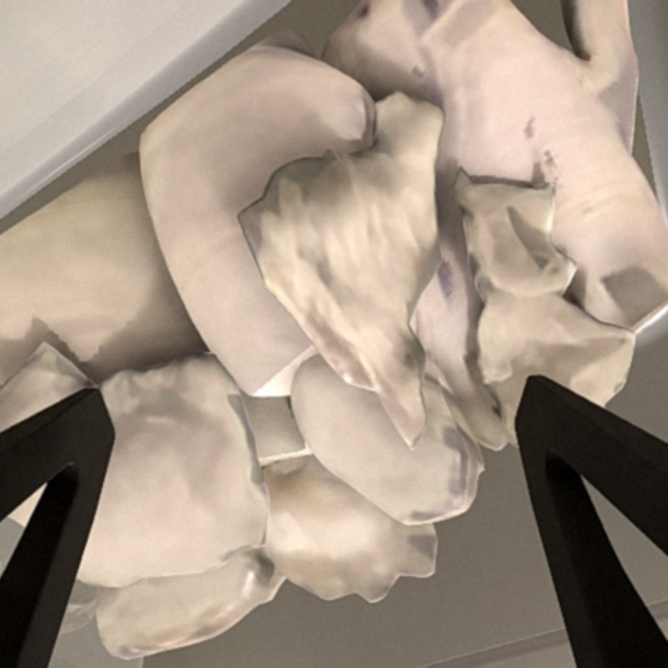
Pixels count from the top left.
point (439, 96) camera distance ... 153 mm.
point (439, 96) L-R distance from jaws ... 38 mm to the right.
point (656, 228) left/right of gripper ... Right.
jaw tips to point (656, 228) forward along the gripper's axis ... 91 mm.
